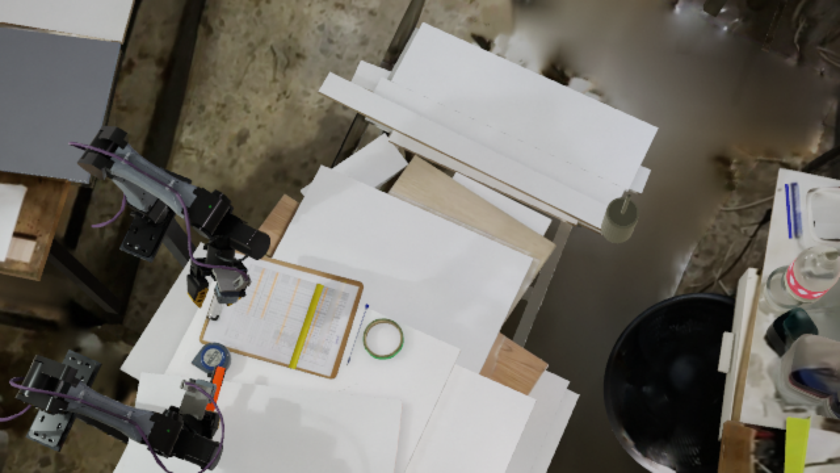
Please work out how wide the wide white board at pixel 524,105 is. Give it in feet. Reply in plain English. Probably around 0.6 ft.
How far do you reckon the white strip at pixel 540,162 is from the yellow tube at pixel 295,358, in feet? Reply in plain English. My estimate is 2.7 ft.
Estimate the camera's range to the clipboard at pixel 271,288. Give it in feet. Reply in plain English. The camera is 9.7 ft from the clipboard at pixel 271,288.
